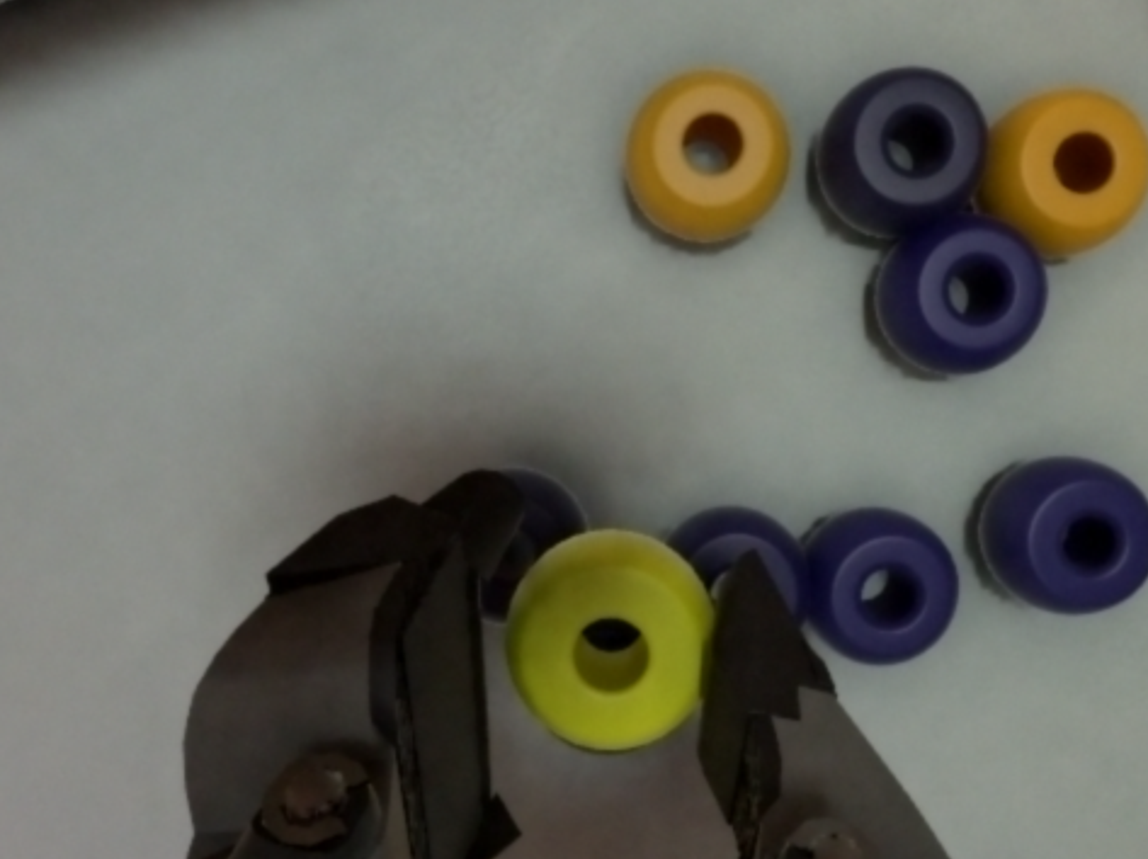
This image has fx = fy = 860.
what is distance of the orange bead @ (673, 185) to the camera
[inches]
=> 6.1
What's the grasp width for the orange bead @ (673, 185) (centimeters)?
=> 3.0
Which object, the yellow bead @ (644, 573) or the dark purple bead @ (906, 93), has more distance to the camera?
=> dark purple bead
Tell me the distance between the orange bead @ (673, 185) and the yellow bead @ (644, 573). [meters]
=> 0.075
